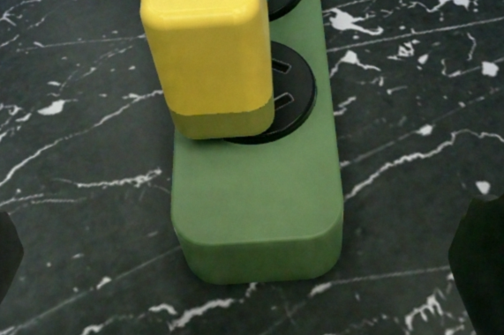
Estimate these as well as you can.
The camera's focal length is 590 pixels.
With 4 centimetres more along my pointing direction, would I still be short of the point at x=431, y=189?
yes

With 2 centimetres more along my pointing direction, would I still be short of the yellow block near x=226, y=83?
yes

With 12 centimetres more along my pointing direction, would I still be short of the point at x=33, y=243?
no

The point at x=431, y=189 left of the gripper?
no

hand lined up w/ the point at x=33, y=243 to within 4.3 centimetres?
no

